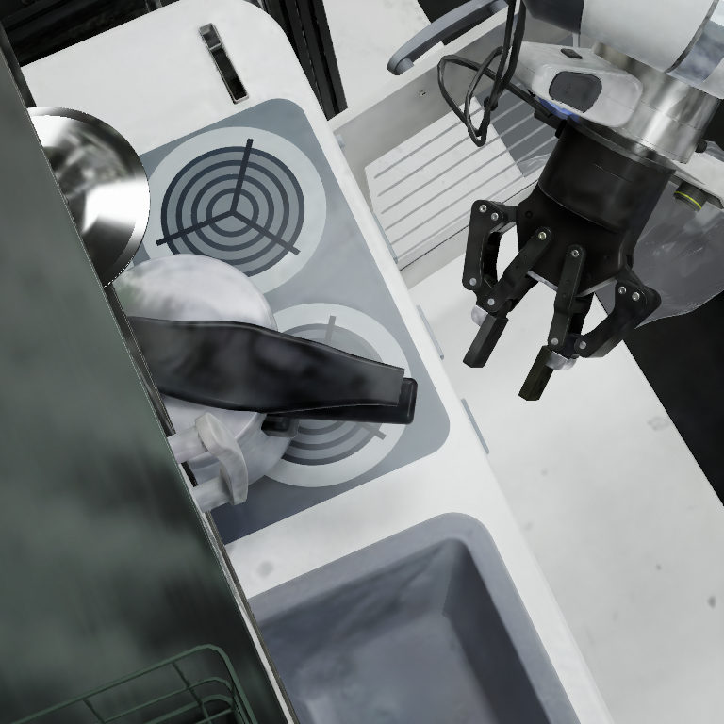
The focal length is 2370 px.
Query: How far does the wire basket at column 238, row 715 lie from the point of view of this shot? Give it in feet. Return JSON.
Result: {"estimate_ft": 3.3}
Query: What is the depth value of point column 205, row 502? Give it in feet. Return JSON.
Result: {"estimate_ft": 3.8}
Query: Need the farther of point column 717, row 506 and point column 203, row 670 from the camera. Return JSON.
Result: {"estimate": "point column 717, row 506"}
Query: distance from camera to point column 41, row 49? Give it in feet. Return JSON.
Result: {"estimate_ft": 5.4}
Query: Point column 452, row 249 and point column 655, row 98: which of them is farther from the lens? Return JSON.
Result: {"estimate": "point column 452, row 249"}
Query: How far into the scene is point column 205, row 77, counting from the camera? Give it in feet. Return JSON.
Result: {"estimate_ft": 5.0}
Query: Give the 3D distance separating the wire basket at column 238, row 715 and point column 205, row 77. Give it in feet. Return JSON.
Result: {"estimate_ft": 2.0}
